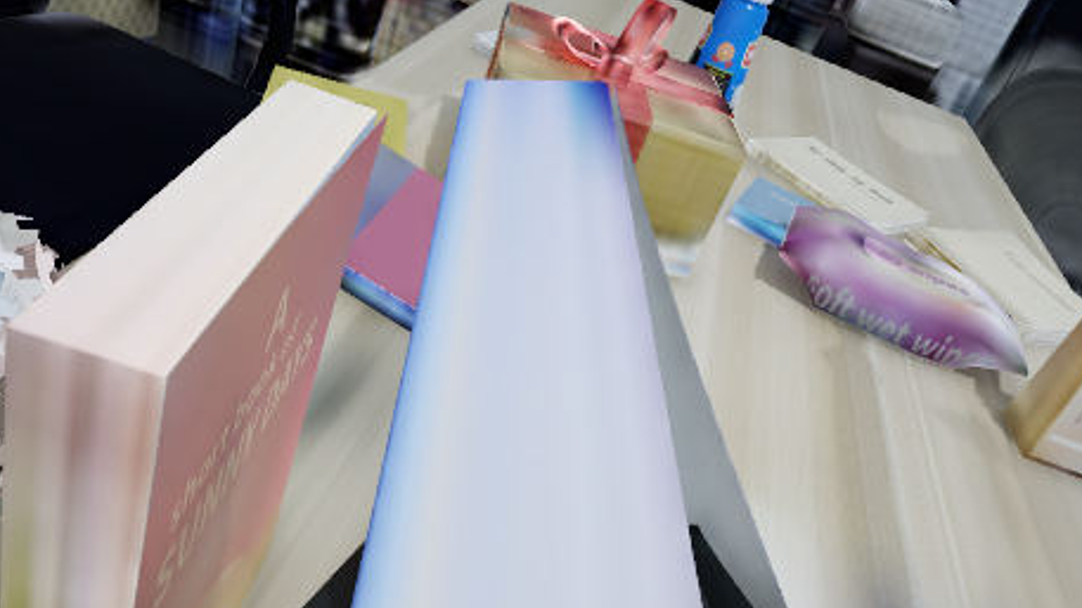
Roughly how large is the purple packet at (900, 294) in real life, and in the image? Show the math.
Physical size ~ 22.4 cm
Endpoints: (784, 236), (1024, 356)
Apparent size = sqrt((1024 - 784)**2 + (356 - 236)**2) = 268 px
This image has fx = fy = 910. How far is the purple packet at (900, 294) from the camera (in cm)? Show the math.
Depth = focal length * physical size / apparent size = 910 * 22.4 / 268 = 76.1 cm
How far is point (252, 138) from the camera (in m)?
0.250
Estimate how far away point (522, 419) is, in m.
0.091
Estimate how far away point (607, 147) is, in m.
0.150
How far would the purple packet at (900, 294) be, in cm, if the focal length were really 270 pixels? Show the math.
Depth = focal length * physical size / apparent size = 270 * 22.4 / 268 = 22.6 cm
